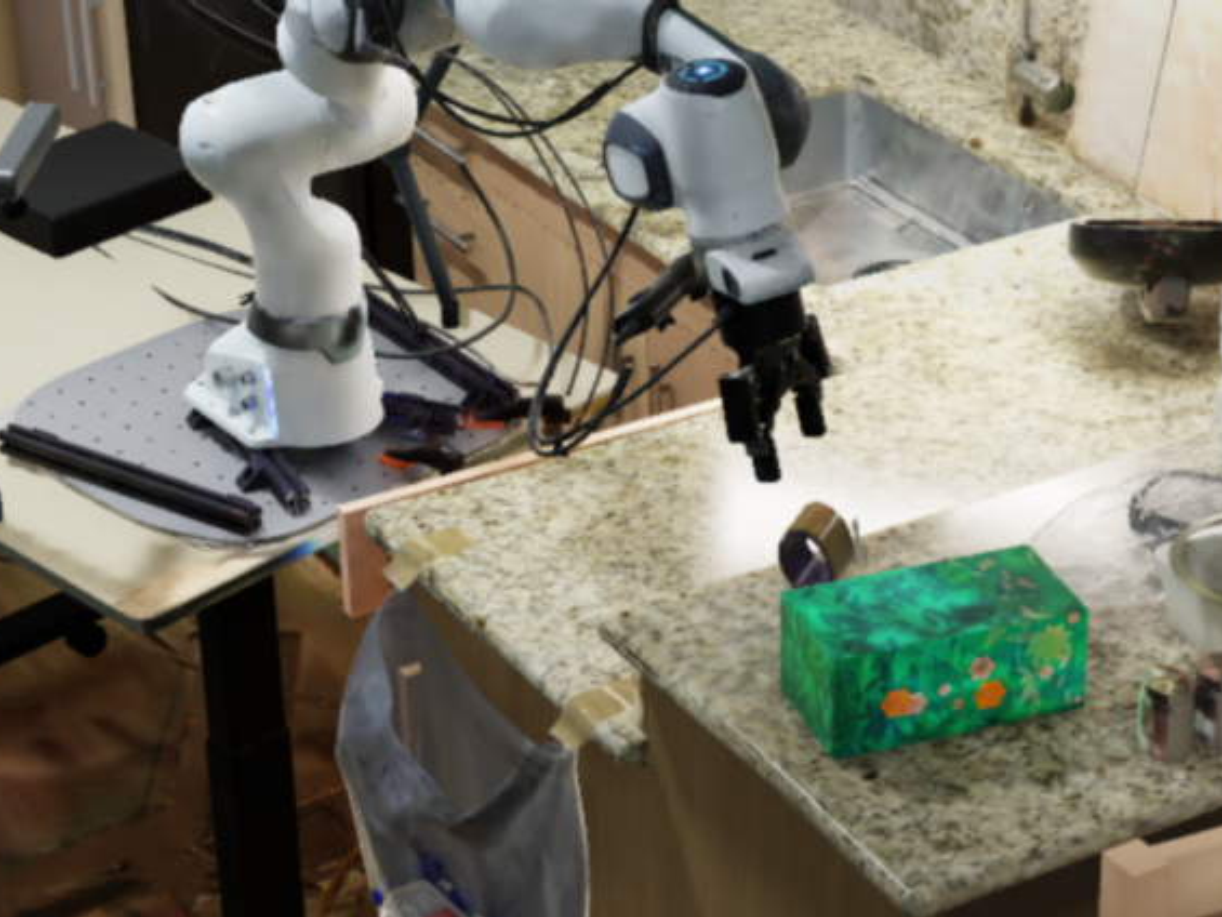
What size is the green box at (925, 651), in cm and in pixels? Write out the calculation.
Real span ≈ 25.2 cm
Edge pixels: (780, 681), (1087, 620)
Apparent span = √((1087 − 780)² + (681 − 620)²) = 313 px
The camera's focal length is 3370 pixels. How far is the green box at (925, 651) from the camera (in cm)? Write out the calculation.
Depth = focal length × real span ÷ apparent span = 3370 × 25.2 ÷ 313 = 271.3 cm
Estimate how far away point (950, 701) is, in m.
2.677
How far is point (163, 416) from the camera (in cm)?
363.6
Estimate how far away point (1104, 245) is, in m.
3.499
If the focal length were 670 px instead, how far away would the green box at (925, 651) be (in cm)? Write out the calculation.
Depth = focal length × real span ÷ apparent span = 670 × 25.2 ÷ 313 = 53.9 cm
